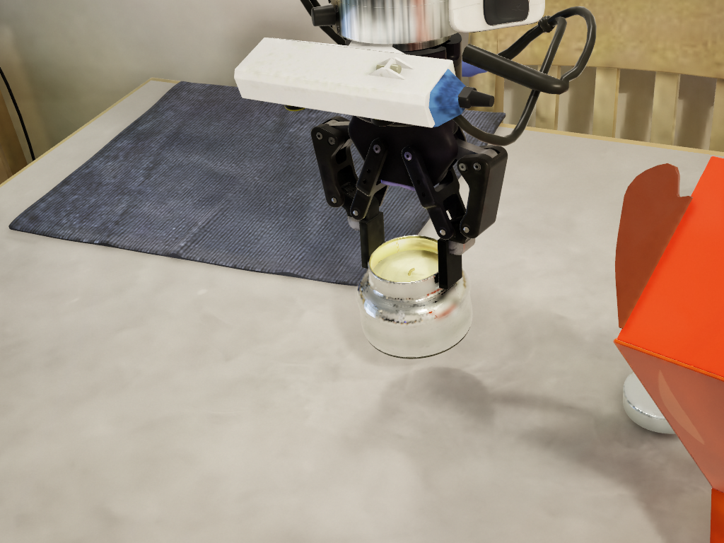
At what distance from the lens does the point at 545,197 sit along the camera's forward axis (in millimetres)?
1040

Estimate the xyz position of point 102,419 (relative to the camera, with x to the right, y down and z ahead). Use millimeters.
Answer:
(-204, 116, 871)

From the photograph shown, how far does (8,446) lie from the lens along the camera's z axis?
0.862 m

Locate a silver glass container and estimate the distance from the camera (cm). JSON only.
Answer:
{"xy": [400, 315], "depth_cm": 77.0}

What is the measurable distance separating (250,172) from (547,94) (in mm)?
325

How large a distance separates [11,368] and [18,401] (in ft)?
0.160

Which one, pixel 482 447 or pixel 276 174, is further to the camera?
pixel 276 174

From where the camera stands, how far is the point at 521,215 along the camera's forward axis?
1020 millimetres

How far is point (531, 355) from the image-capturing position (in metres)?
0.858

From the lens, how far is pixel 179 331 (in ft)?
3.124

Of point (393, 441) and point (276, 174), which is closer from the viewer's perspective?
point (393, 441)

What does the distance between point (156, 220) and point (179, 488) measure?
37.7 centimetres

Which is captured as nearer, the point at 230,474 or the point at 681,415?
the point at 681,415

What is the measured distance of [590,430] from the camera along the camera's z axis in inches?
30.83

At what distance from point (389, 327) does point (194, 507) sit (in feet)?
0.609

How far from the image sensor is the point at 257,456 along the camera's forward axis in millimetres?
812

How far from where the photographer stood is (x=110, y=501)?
796 millimetres

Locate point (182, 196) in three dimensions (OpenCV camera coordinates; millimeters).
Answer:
(-184, -76, 1136)
